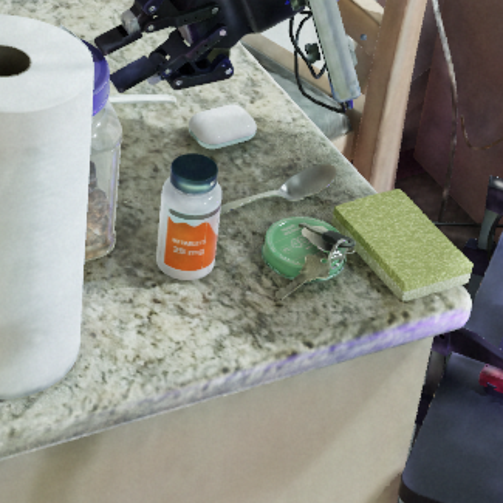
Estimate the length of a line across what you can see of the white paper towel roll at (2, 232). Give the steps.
True size ≈ 30.8 cm
Opposite edges: (2, 13), (2, 399)
Apparent size = 399 − 13 = 386 px
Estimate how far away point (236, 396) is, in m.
1.601
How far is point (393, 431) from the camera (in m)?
1.722
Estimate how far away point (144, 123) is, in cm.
180.6
